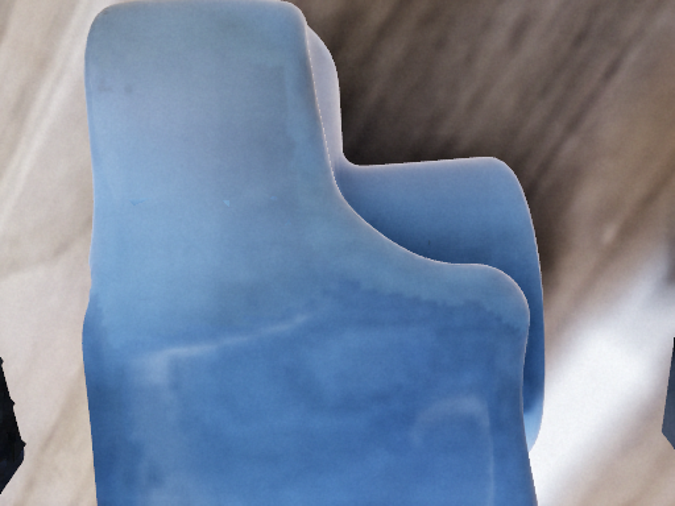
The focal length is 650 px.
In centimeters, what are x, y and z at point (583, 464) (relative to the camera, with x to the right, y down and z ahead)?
(3.7, 3.2, 9.9)

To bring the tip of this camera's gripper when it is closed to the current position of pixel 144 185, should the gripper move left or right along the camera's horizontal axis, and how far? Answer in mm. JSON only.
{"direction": "left", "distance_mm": 17}

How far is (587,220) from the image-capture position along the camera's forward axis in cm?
9.5

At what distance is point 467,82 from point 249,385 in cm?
6.6

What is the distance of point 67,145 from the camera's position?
12.0 centimetres

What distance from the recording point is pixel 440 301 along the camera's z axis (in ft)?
0.16

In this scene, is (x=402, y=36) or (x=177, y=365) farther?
(x=402, y=36)

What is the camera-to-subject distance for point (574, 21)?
9.3 cm

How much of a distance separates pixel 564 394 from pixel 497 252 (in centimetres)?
4.2

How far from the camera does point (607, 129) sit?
0.307ft

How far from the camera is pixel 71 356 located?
0.410ft

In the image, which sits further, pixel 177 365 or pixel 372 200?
pixel 372 200

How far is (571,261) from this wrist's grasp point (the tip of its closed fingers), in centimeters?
4.4

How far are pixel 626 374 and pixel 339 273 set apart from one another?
0.215 feet

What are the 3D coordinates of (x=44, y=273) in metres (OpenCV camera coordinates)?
(-0.056, 0.004, 0.125)

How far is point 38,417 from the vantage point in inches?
5.07

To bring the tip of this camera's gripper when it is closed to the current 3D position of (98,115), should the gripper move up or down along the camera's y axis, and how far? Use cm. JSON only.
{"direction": "up", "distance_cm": 2.3}

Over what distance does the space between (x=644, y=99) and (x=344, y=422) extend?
0.222 feet

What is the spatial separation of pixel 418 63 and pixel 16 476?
4.39 inches

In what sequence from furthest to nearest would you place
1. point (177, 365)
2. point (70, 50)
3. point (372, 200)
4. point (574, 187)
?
point (70, 50) > point (574, 187) > point (372, 200) > point (177, 365)

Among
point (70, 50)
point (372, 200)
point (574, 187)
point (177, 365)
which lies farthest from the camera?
point (70, 50)

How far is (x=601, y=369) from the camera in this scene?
0.10 meters

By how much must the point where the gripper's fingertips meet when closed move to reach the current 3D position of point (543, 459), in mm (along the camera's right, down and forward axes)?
(31, 21, 30)

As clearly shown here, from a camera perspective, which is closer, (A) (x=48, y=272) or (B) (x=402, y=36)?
(B) (x=402, y=36)

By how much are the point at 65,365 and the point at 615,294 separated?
3.89 inches

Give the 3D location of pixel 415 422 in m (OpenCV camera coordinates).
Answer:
(0.006, 0.014, 0.053)

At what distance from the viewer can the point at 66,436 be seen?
127 millimetres
